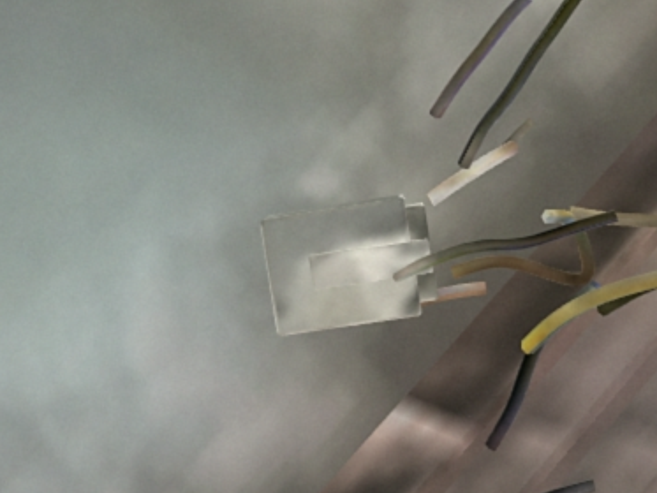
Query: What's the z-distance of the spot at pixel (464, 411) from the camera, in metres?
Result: 0.348 metres
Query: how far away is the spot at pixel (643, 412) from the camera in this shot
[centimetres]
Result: 30.4 centimetres
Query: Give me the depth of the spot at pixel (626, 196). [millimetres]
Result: 372 millimetres
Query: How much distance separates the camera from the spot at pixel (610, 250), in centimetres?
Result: 35.8 centimetres
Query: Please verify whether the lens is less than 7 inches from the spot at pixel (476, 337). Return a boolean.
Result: false
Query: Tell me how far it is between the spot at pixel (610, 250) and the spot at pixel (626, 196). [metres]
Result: 0.020 metres
